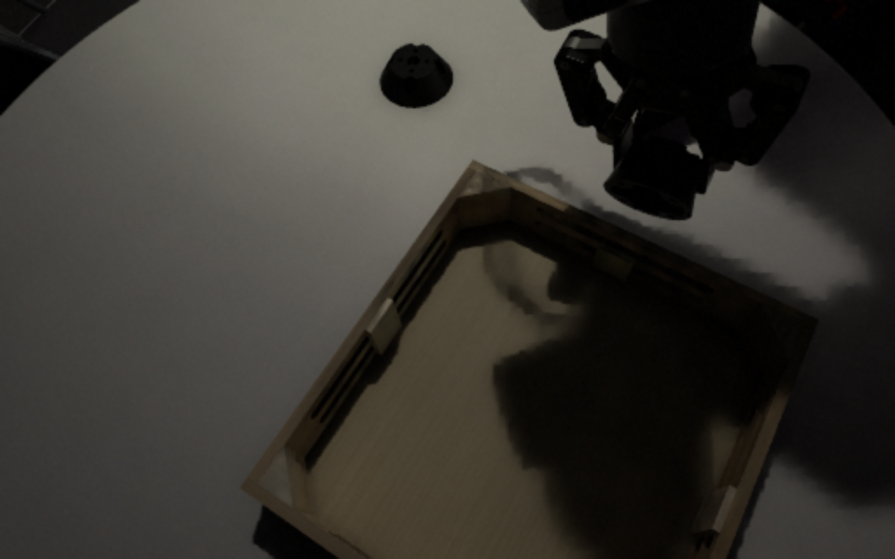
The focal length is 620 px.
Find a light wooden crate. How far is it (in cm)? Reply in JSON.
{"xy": [659, 372], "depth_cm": 47.5}
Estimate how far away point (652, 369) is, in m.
0.476
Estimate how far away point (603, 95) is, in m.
0.419
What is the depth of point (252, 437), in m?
0.475
